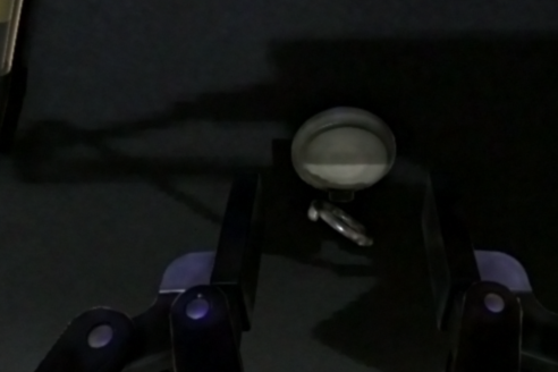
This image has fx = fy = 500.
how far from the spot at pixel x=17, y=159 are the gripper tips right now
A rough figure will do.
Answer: That's about 11 cm.
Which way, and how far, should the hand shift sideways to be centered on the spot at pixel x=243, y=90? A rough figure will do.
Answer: Around 3 cm to the left.
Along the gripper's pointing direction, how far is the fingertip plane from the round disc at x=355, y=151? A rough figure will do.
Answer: That'd be 1 cm.
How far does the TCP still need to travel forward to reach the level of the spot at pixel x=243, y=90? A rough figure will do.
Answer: 2 cm more.
